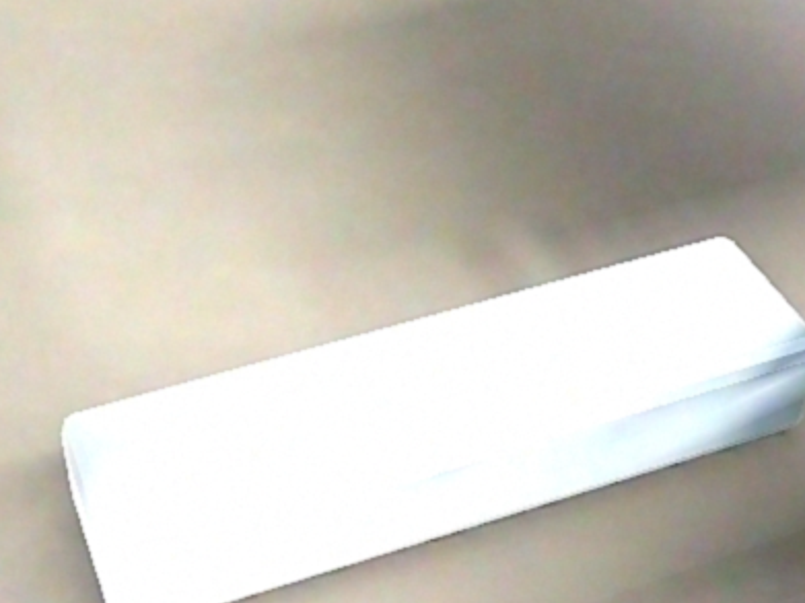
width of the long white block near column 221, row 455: 2.7 inches
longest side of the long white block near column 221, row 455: 9.4 inches
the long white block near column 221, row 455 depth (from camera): 17.9 inches
